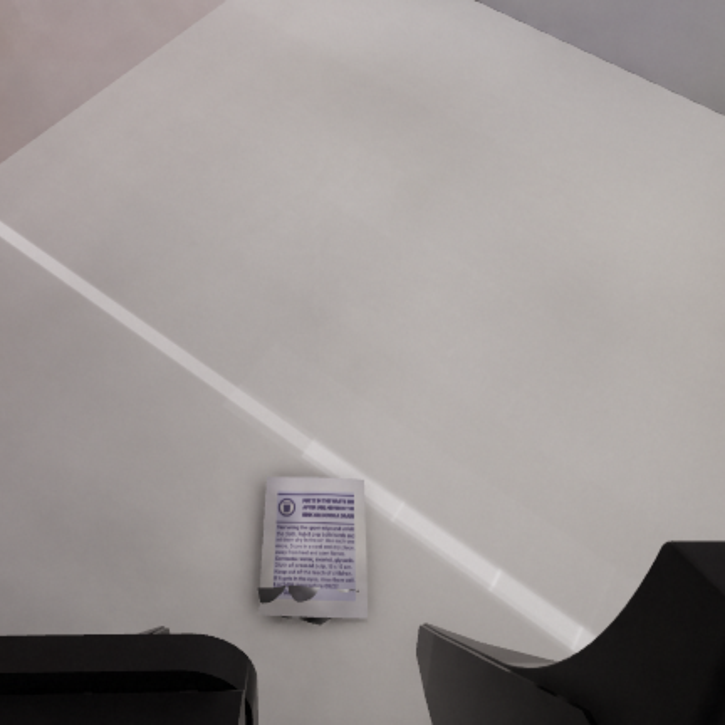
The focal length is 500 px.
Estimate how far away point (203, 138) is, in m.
0.31
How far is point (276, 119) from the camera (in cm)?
31.8
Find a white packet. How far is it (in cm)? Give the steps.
Position in the image: (314, 542)
Edges: (261, 551), (365, 551)
Apparent size = 365 - 261 = 104 px
Actual size ≈ 4.4 cm
Depth = focal length · actual size / apparent size = 500 · 4.4 / 104 = 21.2 cm
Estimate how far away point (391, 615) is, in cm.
20.6
